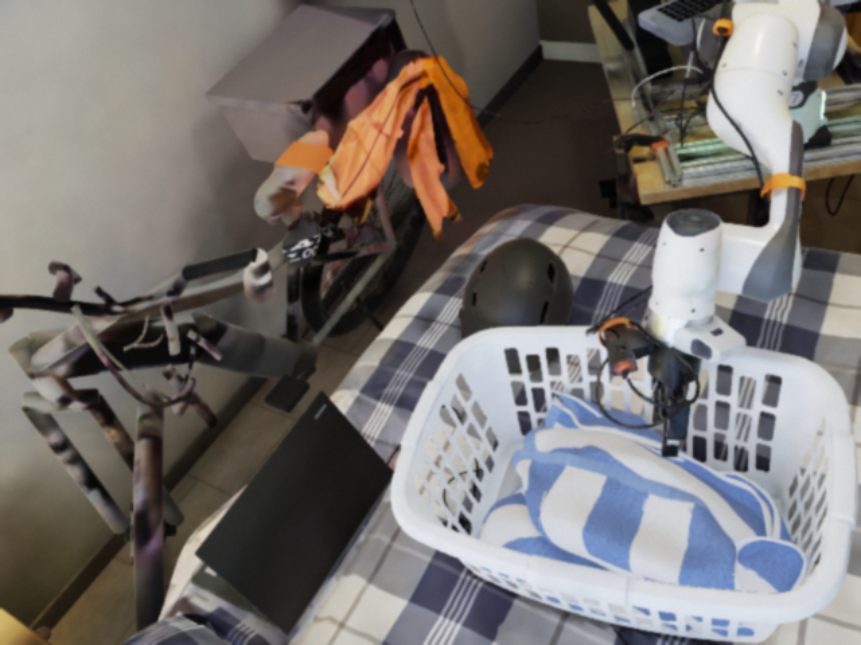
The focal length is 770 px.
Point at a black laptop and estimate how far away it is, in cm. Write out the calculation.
Location: (293, 548)
Endpoints: (234, 605), (353, 427)
Size in the image = √((353 − 234)² + (605 − 427)²) = 214 px
Physical size ≈ 35.7 cm
Depth = focal length × physical size ÷ size in the image = 770 × 35.7 ÷ 214 = 128.5 cm
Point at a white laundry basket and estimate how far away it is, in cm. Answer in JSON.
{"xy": [494, 395], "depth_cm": 133.1}
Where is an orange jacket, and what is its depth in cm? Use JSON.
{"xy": [359, 157], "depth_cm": 188.5}
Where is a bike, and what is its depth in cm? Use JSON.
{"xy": [105, 341], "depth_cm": 161.9}
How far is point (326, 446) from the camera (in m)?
1.310
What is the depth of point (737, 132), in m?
1.085
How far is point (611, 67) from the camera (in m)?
2.100
